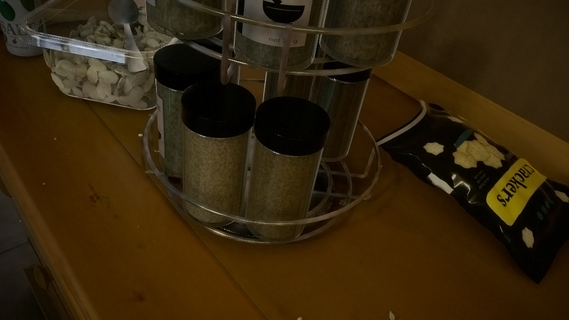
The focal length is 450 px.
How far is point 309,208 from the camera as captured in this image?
0.35 m

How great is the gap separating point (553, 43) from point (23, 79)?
1.613 ft

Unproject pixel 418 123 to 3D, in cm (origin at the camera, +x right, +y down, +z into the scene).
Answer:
(11.7, -3.2, 39.5)

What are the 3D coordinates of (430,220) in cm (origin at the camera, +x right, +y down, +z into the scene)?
(11.9, 4.9, 36.7)

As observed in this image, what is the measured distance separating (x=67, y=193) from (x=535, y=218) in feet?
1.17

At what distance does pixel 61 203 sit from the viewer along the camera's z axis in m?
0.33

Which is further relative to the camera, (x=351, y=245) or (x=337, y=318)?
(x=351, y=245)

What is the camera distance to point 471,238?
358 mm

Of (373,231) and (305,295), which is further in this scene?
(373,231)

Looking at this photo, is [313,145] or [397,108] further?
[397,108]

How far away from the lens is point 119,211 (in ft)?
1.08

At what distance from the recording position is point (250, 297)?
0.29 m

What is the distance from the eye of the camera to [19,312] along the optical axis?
116.3 cm

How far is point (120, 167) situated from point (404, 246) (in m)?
0.23

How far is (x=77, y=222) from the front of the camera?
0.32 m

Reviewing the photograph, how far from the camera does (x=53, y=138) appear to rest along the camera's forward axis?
1.252 ft

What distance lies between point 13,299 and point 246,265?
45.45 inches

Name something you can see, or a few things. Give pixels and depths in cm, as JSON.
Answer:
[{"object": "spice rack", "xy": [322, 207], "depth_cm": 35.2}, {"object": "dark snack bag", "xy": [509, 181], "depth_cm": 35.9}]
